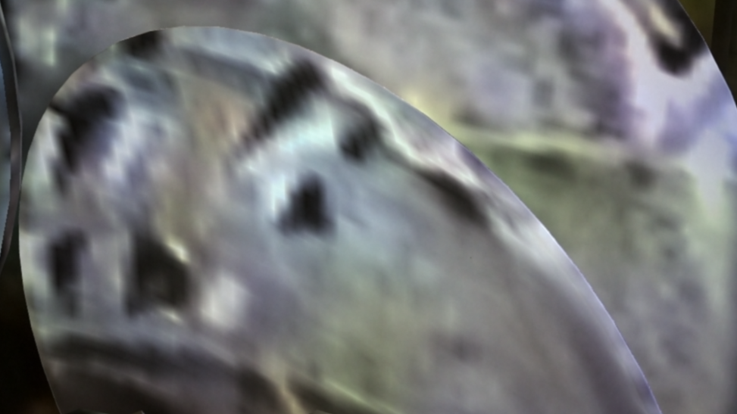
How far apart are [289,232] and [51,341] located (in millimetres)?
99

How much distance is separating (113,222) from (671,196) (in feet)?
0.459

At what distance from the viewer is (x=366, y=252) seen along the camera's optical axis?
0.597 m

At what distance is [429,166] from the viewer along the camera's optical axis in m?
0.562

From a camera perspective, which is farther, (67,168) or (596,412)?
(67,168)

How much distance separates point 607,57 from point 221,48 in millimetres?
89

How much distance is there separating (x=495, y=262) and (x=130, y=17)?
0.131 metres

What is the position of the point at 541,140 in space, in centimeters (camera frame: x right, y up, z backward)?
(4.1, 1.6, -61.9)

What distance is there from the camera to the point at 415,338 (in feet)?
1.969

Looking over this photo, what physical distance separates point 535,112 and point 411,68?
0.032 m

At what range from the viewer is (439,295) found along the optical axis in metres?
0.587

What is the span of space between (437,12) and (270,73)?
0.054m

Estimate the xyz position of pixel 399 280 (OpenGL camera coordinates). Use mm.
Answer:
(7, -17, -594)

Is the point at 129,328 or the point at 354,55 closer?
the point at 354,55

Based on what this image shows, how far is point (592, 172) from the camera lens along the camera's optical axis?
0.617m

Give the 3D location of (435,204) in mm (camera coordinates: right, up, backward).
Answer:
(15, 0, -570)

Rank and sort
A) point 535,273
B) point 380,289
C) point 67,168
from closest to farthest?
1. point 535,273
2. point 380,289
3. point 67,168

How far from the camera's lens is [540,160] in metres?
0.622

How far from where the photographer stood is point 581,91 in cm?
60.8

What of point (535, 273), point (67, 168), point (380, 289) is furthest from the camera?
point (67, 168)

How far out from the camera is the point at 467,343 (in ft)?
1.931

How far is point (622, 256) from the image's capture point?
2.048 ft

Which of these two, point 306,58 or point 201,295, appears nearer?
point 306,58
